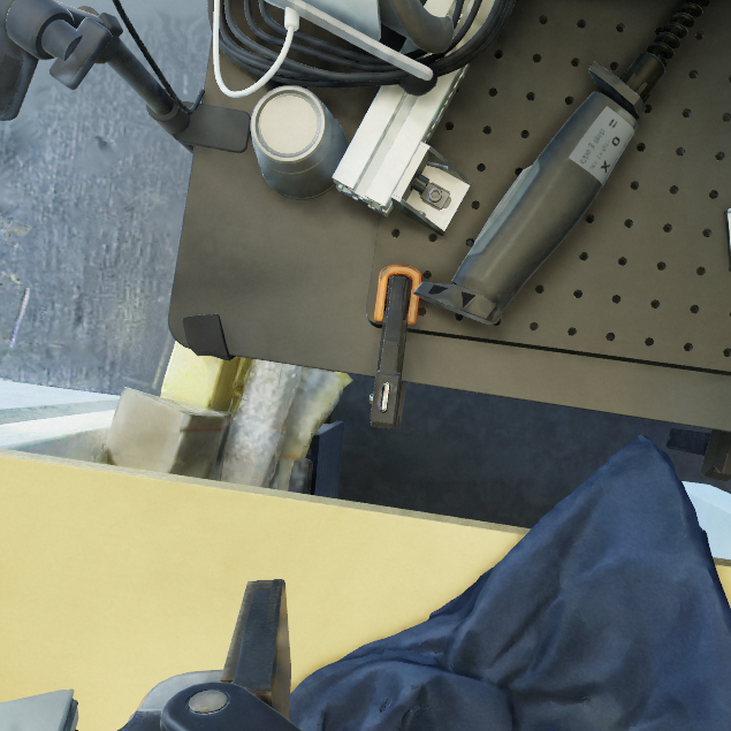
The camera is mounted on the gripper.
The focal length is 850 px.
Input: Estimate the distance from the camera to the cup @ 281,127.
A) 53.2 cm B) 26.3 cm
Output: A
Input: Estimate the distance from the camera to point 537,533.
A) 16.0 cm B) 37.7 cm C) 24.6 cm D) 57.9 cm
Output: D
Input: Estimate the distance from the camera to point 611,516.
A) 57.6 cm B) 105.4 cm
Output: A
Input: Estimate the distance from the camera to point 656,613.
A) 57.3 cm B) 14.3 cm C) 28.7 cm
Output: A
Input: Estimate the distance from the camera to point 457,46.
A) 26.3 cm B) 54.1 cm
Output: B
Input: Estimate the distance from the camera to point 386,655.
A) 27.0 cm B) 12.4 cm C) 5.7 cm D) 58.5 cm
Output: D
